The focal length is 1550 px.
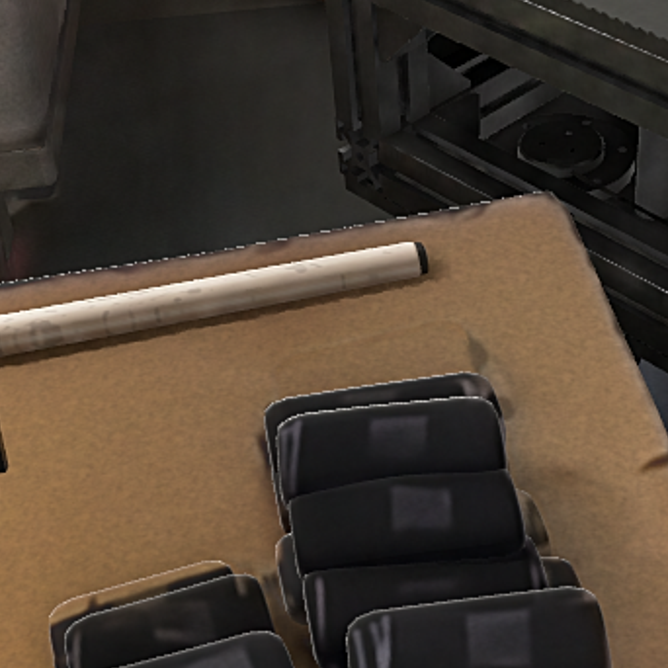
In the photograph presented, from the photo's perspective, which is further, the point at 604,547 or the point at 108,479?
the point at 108,479

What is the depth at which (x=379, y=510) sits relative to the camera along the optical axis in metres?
0.494

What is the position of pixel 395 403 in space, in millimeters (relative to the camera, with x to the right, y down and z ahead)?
(22, 25, 556)

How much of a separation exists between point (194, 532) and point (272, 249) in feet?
0.542

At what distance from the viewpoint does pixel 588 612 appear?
0.463 m

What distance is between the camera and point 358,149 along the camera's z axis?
0.914m

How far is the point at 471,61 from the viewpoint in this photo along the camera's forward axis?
0.954m

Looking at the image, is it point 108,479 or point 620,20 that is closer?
point 108,479

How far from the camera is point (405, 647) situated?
1.485 ft

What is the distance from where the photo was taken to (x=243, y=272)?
660 mm

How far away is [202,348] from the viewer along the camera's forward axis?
641 millimetres

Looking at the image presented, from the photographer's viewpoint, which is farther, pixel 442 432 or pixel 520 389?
pixel 520 389

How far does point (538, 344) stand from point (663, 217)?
284 mm

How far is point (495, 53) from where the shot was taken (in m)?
0.779

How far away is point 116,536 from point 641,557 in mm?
190

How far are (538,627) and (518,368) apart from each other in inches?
6.91

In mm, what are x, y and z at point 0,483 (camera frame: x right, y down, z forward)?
(-127, 57, 592)
